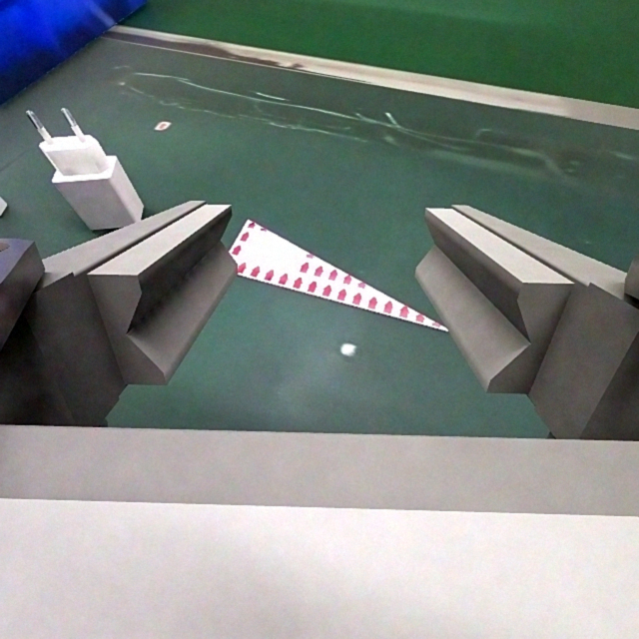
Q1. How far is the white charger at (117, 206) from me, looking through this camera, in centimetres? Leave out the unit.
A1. 23.8

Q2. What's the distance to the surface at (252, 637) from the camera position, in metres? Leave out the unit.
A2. 0.013

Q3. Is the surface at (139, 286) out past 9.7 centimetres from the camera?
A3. No

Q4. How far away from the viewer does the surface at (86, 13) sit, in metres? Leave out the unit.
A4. 0.403

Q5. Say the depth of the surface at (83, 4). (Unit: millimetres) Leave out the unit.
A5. 396

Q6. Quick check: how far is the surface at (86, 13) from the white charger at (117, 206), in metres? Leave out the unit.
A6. 0.359

